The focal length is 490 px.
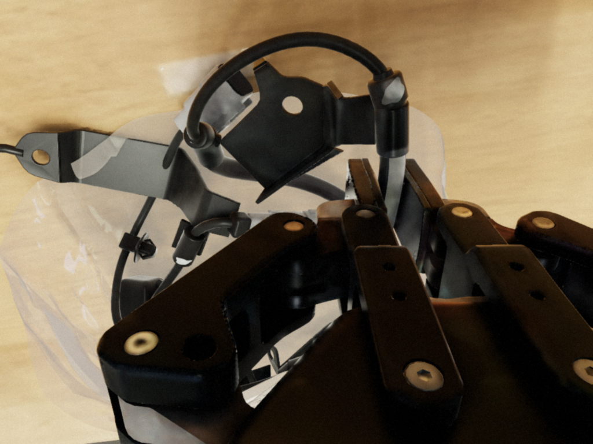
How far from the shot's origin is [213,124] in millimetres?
196

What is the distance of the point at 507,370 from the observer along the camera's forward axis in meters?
0.081

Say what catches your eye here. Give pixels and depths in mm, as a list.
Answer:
- black cable assembly (289,145): 169 mm

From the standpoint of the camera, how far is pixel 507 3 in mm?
186

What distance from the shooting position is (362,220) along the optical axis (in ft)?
0.394

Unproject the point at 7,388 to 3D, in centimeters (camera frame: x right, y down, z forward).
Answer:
(-21.0, 12.1, 35.8)

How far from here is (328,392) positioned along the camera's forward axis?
7.6cm

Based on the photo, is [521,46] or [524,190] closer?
[521,46]

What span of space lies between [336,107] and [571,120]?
0.136 metres

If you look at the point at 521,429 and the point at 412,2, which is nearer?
the point at 521,429

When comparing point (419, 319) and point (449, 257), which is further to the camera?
point (449, 257)

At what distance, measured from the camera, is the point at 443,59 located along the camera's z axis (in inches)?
7.89

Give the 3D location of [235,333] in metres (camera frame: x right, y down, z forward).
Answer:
(-0.014, 0.025, 0.110)

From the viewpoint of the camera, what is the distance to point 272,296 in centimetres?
13.0

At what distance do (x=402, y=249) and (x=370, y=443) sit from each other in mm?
43

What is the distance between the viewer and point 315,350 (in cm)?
8.6

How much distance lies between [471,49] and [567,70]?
4.4 cm

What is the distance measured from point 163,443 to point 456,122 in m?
0.185
